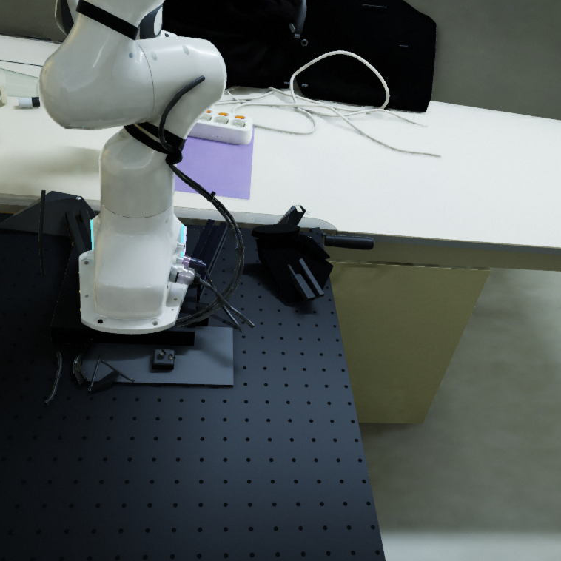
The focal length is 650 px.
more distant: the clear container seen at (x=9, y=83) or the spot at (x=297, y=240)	the clear container seen at (x=9, y=83)
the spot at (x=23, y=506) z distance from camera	81 centimeters
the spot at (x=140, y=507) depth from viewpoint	83 centimeters
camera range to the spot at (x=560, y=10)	168 centimeters
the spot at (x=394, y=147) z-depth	162 centimeters
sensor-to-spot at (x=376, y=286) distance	151 centimeters
